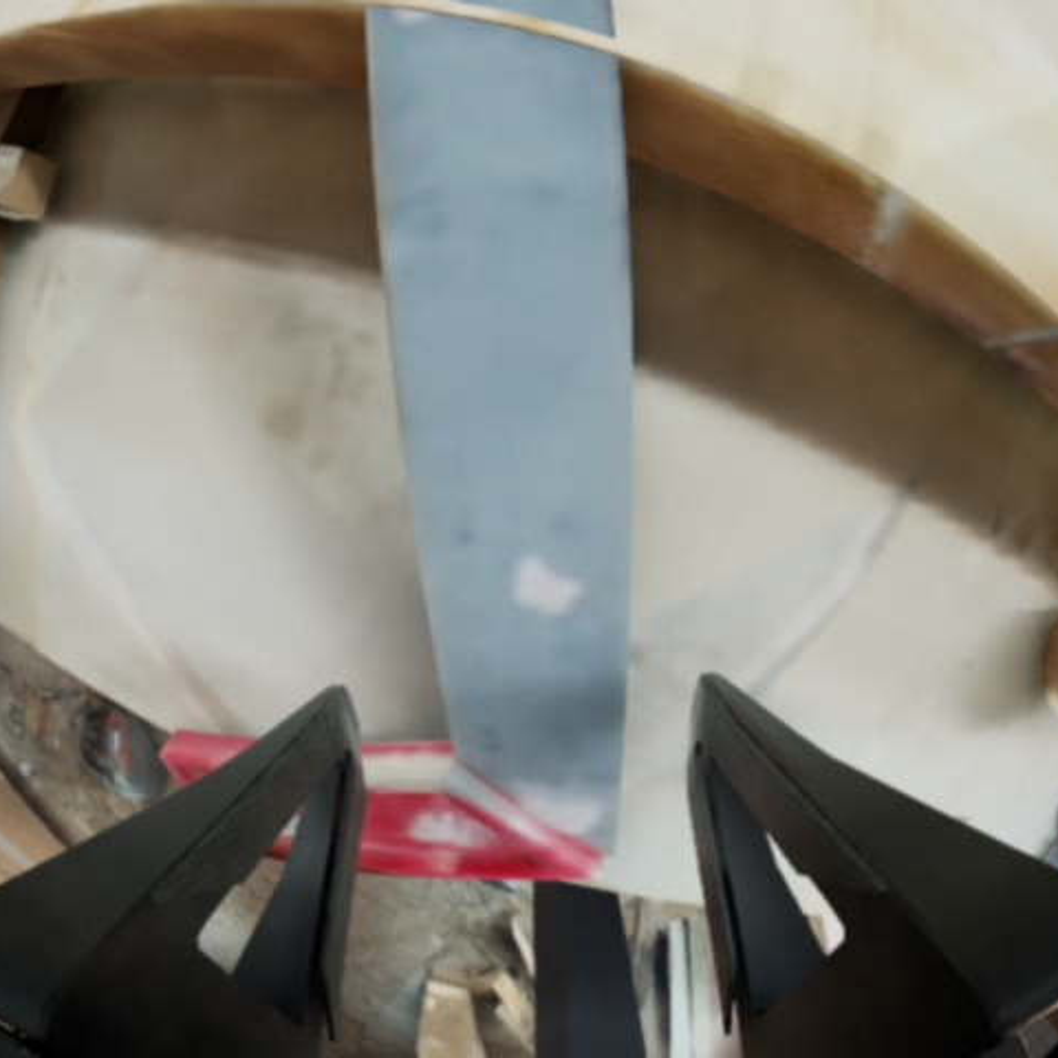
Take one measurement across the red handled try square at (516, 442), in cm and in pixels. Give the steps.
Physical size ~ 3.8 cm
Edge pixels: (401, 441), (632, 444)
Size in pixels = sqrt((632 - 401)**2 + (444 - 441)**2) = 231 px
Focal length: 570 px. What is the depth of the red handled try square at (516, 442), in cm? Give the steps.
Depth = focal length * physical size / size in pixels = 570 * 3.8 / 231 = 9.4 cm
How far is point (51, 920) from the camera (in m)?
0.030
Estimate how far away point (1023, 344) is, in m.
0.084
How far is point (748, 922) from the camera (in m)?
0.069
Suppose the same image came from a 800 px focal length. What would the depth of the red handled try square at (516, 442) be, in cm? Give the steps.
Depth = focal length * physical size / size in pixels = 800 * 3.8 / 231 = 13.2 cm
